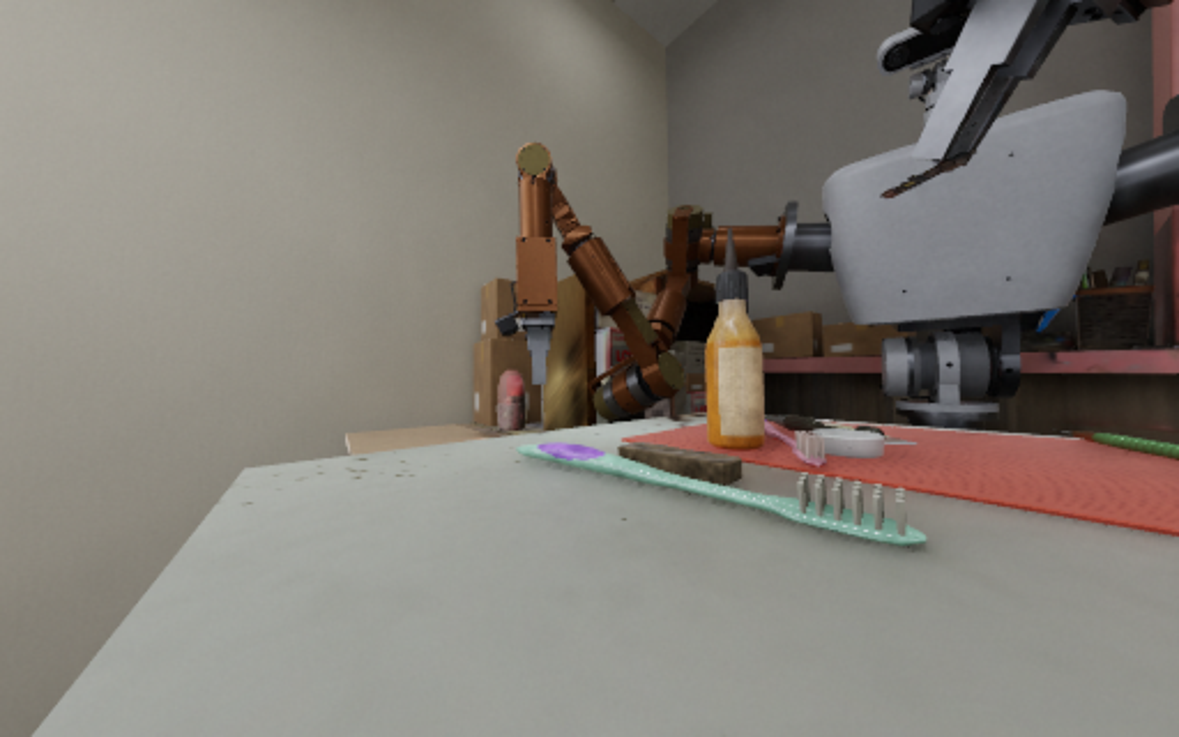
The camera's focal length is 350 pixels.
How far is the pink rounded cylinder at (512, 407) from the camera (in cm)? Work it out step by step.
True span ≈ 14.4 cm
Opposite edges: (512, 371), (512, 430)
Span in the image = 430 - 371 = 59 px
Depth = focal length · true span / span in the image = 350 · 14.4 / 59 = 85.4 cm
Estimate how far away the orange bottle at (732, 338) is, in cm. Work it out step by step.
True span ≈ 10.4 cm
Opposite edges: (731, 271), (736, 451)
Span in the image = √((736 - 731)² + (451 - 271)²) = 180 px
Depth = focal length · true span / span in the image = 350 · 10.4 / 180 = 20.2 cm
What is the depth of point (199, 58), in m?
0.72
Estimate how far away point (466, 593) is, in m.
0.07
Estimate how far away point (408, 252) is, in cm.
94.5
